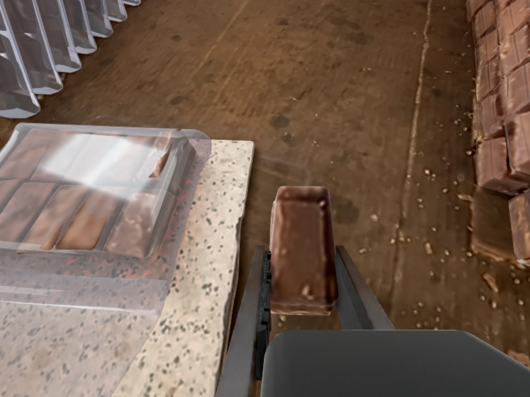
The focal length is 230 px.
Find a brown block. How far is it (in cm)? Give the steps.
Pixel: (307, 264)
Opposite edges: (302, 186), (304, 314)
Size in the image = √((304 - 302)² + (314 - 186)²) = 128 px
Physical size ≈ 6.1 cm
Depth = focal length · physical size / size in the image = 230 · 6.1 / 128 = 11.0 cm
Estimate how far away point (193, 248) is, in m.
0.183
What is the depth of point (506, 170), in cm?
18.6
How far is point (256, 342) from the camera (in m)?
0.069
